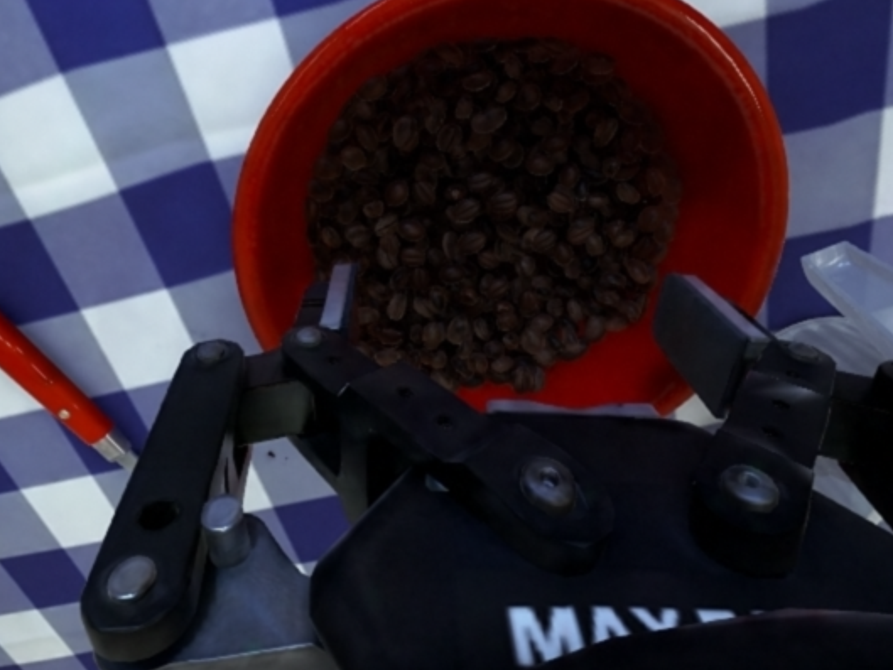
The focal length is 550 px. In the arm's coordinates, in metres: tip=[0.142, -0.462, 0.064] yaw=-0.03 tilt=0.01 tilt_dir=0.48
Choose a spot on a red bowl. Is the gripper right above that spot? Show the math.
Red bowl: at (735, 225)
Going straight down, the gripper lands at: (483, 239)
Error right in the image ≈ 0.073 m
Error up in the image ≈ 0.017 m
Image right, in the arm's axes = (cos(yaw), sin(yaw)) = (cos(-0.03), sin(-0.03)) = (1.000, -0.030)
Image up, in the arm's axes = (-sin(yaw), cos(yaw)) = (0.030, 1.000)
Move = error right × image right + error up × image up = 0.073 × (1.000, -0.030) + 0.017 × (0.030, 1.000) = (0.074, 0.015) m
New position = tip + move = (0.142, -0.462) + (0.074, 0.015) = (0.216, -0.447) m
Distance to move = √(0.074² + 0.015²) = 0.076 m
Lined up (within 0.02 m)? 0.076 ≥ 0.02, so no
